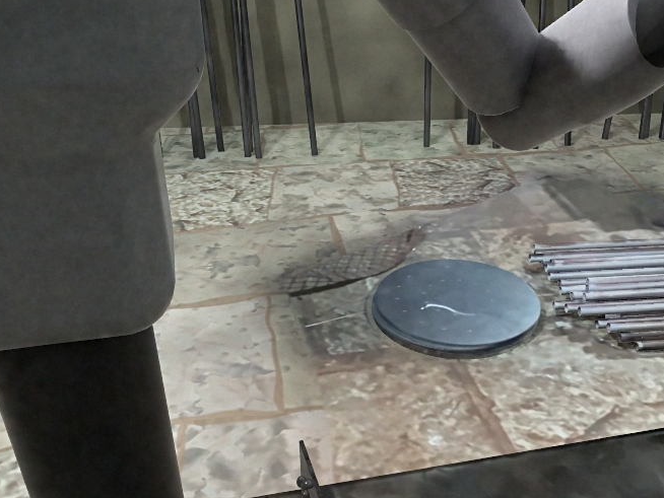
* **pixel (68, 229) → the round metal disc at (418, 315) length:** 1698 millimetres.
* **pixel (101, 338) → pixel (435, 322) length:** 1611 millimetres.
* **pixel (100, 14) → pixel (343, 488) length:** 350 millimetres.
